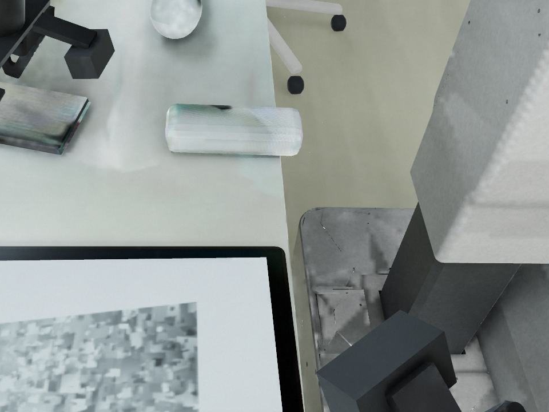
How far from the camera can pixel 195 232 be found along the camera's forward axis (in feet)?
1.785

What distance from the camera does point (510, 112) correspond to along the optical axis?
2.051 ft

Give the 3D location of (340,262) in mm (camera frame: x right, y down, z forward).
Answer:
(117, 100, 1140)

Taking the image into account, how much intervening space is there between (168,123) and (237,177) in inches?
3.19

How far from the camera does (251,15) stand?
30.38 inches

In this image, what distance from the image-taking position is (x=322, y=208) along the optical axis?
4.002ft

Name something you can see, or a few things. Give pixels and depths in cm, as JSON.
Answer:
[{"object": "case", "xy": [250, 139], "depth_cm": 59.1}]

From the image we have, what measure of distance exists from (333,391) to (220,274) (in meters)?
0.296

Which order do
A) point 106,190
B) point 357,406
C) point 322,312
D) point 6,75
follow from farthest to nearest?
point 322,312 > point 6,75 > point 106,190 > point 357,406

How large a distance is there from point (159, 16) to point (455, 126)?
360mm

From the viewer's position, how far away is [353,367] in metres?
0.224

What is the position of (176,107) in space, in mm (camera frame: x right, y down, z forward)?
(-93, -93, 597)

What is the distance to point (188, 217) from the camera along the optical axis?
0.554 metres

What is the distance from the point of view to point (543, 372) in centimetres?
89.1

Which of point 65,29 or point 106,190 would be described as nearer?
point 65,29

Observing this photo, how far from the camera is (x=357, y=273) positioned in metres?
1.130

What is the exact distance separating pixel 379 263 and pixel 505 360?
0.269 m

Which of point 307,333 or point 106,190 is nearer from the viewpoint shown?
point 106,190
